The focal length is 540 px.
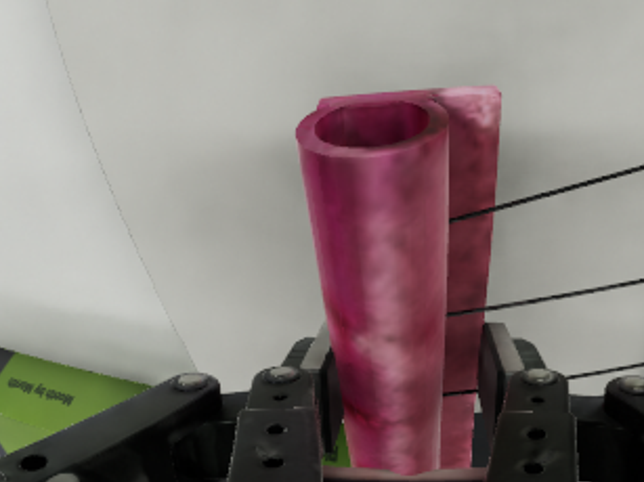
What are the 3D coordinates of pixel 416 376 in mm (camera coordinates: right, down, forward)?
(20, 30, 116)

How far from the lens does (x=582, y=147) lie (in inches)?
5.44

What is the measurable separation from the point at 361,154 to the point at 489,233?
0.157 feet

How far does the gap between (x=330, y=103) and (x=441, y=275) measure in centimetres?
4.1

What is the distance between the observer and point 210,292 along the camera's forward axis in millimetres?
188

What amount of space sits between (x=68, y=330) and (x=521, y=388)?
250mm

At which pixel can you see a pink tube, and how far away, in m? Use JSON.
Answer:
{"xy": [418, 174], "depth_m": 0.088}

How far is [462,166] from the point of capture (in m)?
0.110

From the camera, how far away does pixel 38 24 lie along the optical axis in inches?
7.12

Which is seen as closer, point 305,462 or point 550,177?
point 305,462

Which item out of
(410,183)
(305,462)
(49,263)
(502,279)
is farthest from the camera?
(49,263)

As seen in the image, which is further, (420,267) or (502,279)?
(502,279)

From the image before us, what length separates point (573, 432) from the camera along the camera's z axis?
0.225 feet

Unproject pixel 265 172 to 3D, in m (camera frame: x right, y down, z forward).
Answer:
(-0.017, -0.020, 0.159)

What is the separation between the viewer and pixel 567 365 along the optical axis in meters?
0.184

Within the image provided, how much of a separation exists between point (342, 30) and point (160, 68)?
5.4 cm

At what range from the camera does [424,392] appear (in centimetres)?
12.2

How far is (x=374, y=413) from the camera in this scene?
0.409 ft
